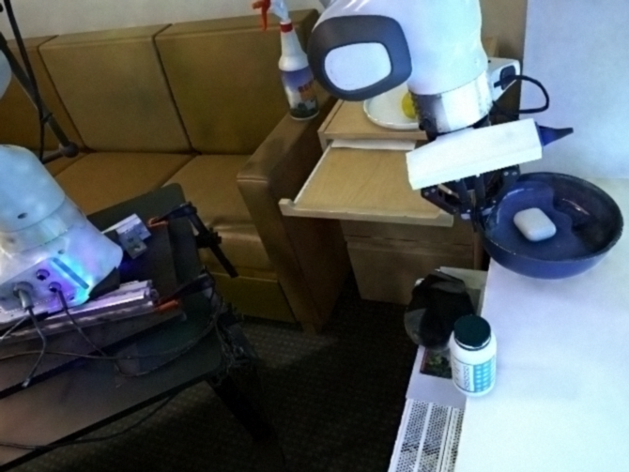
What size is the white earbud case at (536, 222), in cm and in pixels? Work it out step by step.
Actual size ≈ 4.4 cm
Edge pixels: (522, 233), (546, 215)
Size in the image = √((546 - 522)² + (233 - 215)²) = 30 px
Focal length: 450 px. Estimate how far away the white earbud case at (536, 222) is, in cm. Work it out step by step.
Distance = focal length · actual size / size in the image = 450 · 4.4 / 30 = 66.0 cm
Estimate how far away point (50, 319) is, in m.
0.75
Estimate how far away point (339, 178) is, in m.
1.06
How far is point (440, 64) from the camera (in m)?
0.45
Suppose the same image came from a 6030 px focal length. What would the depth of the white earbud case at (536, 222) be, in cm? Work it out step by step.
Distance = focal length · actual size / size in the image = 6030 · 4.4 / 30 = 884.4 cm
